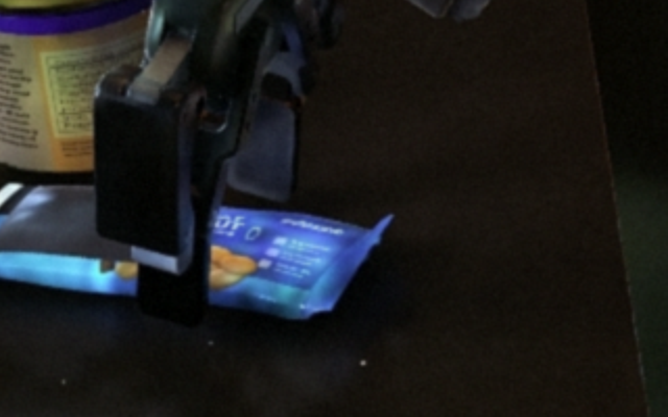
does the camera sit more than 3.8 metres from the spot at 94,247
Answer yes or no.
no

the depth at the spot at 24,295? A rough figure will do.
1.6 metres

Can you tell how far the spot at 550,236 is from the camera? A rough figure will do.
1.6 metres

